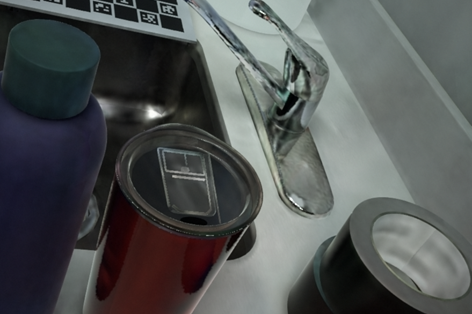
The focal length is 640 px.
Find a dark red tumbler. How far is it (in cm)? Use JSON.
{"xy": [137, 252], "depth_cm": 36.3}
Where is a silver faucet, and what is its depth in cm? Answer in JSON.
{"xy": [283, 112], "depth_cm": 67.6}
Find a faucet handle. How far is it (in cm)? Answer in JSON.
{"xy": [306, 70], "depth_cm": 63.2}
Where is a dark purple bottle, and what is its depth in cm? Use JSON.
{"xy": [31, 210], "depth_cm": 31.7}
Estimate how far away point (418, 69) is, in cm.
72.1
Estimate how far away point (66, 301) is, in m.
0.458
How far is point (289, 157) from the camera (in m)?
0.653
